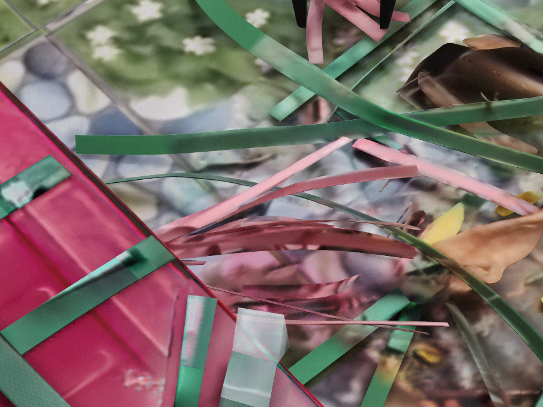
Prompt: Guess how far the spot at pixel (385, 382) is from the lens. Round it.
Response: 1.3 m

Prompt: How far is the spot at pixel (251, 199) from me, looking through this camera? Round it.
Response: 1.3 m

Prompt: Work out how far the spot at pixel (486, 278) is from the camera's viewpoint. Round it.
Response: 1.3 m

Prompt: closer to camera: the green strip located at (88, 298) or the pink strips located at (317, 235)?
Response: the green strip

